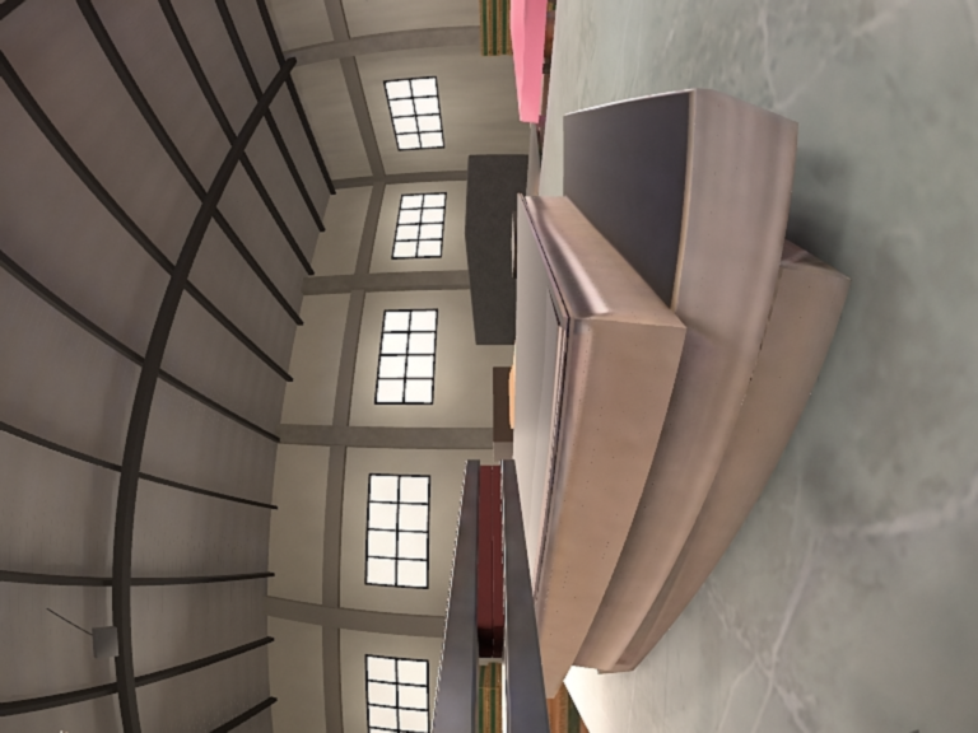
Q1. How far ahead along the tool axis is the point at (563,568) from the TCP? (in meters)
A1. 0.032 m

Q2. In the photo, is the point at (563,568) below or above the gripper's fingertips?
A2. below

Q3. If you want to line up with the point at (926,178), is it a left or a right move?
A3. right

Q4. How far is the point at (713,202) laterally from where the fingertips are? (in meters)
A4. right 0.068 m

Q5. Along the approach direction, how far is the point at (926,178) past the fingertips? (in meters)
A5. 0.018 m

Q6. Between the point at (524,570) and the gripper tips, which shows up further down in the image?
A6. the point at (524,570)

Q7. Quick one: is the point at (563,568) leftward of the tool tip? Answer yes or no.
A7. no

